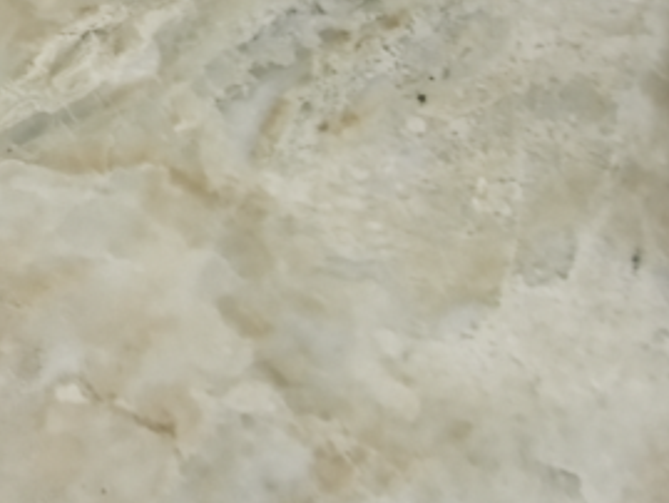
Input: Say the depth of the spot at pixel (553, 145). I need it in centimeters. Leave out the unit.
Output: 28.5
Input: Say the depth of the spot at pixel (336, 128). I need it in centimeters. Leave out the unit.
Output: 28.4
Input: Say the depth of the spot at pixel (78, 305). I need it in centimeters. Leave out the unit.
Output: 27.8
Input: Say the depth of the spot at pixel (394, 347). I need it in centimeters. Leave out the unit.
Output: 27.9
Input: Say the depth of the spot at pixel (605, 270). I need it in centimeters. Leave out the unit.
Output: 28.2
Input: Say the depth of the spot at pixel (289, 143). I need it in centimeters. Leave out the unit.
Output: 28.3
